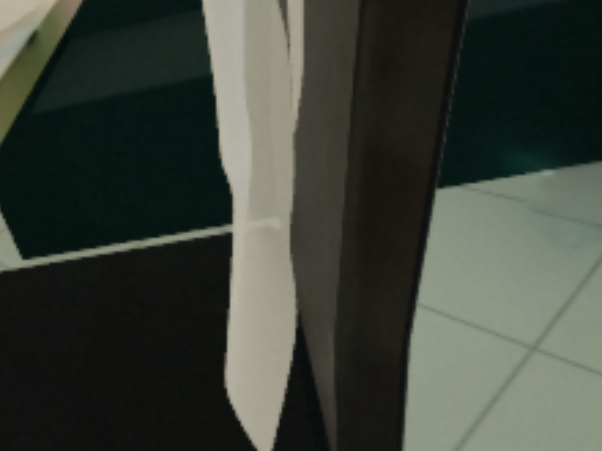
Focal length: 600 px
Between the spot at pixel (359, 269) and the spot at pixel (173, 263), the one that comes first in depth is the spot at pixel (359, 269).
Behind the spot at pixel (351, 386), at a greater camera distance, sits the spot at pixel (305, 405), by 122 millimeters.
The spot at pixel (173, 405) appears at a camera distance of 552 millimeters.
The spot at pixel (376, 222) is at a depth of 357 millimeters.
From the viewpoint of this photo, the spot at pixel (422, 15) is 302 millimeters away.
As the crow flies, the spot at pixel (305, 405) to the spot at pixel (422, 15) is 359 millimeters.
